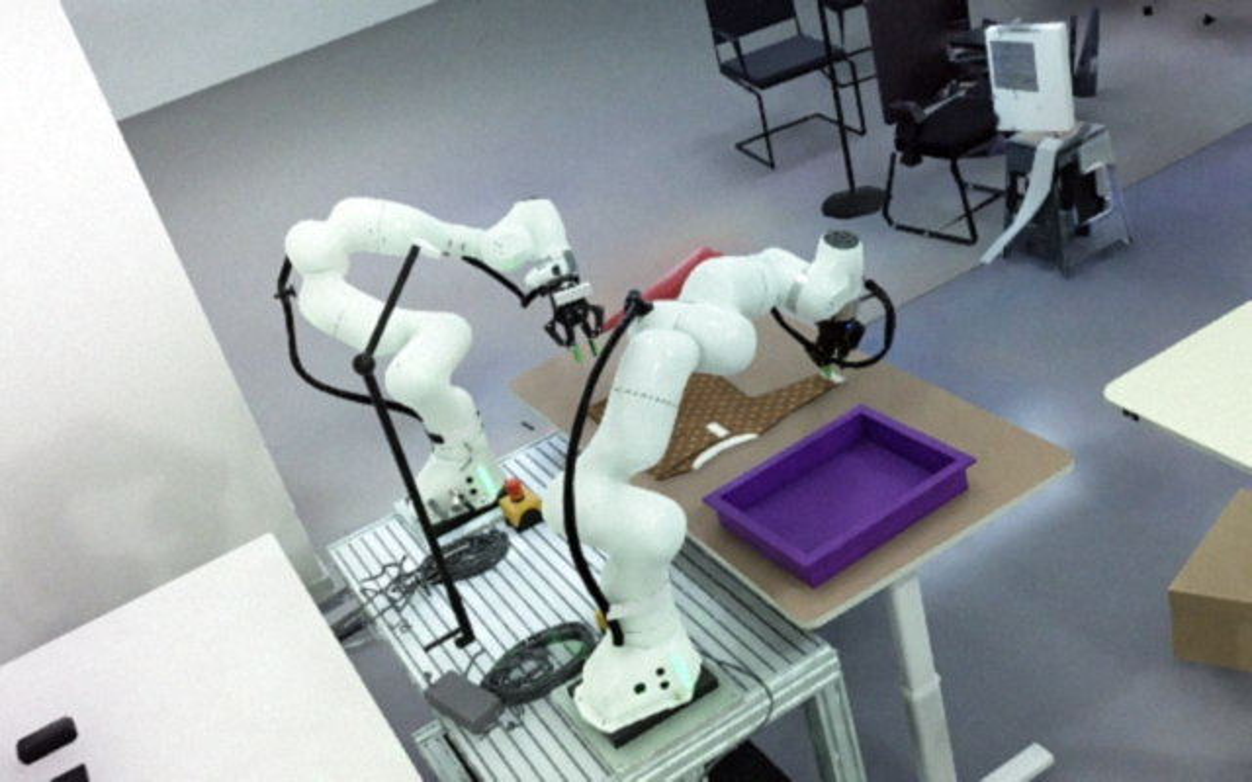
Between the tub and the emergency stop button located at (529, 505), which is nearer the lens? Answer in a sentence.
That would be the tub.
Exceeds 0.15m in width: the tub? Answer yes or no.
yes
